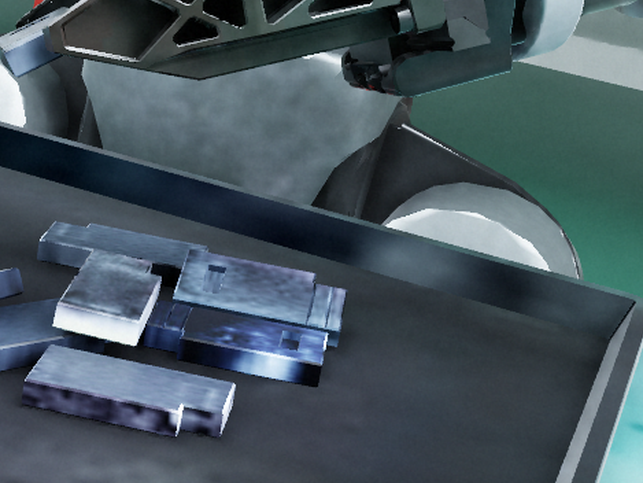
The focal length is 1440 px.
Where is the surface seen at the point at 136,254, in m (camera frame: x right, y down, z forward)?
(-0.048, 0.003, 0.372)

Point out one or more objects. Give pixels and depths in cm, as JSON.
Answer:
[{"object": "blue-grey rectangular block", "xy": [17, 52], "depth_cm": 29.0}]

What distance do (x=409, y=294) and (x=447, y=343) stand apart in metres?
0.031

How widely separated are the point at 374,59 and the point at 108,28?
70 mm

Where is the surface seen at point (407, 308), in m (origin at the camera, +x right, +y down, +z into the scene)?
(0.023, 0.018, 0.387)

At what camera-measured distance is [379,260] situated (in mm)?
408

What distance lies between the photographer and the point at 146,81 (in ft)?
1.916

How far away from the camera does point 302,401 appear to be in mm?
324

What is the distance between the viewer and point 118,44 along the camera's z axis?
0.949 ft

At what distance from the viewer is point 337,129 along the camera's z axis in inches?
22.45

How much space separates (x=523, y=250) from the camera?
1.815ft

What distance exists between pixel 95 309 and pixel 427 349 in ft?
0.296

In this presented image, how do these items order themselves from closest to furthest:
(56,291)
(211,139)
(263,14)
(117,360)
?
1. (263,14)
2. (117,360)
3. (56,291)
4. (211,139)

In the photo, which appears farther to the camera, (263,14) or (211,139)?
(211,139)

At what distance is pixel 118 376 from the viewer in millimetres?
305

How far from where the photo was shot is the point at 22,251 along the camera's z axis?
0.377 meters

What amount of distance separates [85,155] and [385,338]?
0.119 m
